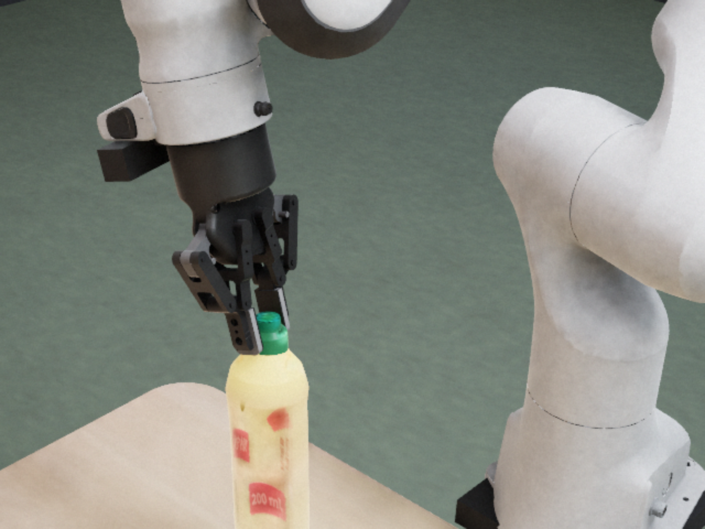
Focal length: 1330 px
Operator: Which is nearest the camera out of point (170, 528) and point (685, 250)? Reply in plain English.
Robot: In this photo, of point (170, 528) and point (685, 250), the one closer to the camera is point (685, 250).
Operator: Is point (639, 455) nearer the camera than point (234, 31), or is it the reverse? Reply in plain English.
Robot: Between point (639, 455) and point (234, 31), the one closer to the camera is point (234, 31).
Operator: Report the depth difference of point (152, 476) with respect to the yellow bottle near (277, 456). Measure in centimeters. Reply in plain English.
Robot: The front-to-back separation from the yellow bottle near (277, 456) back to point (152, 476) is 22.3 cm.
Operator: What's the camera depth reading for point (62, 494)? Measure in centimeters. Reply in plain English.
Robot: Measured from the camera, point (62, 494) is 123.6 cm away.
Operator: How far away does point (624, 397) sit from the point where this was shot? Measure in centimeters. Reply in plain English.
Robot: The camera depth at point (624, 397) is 108.0 cm.
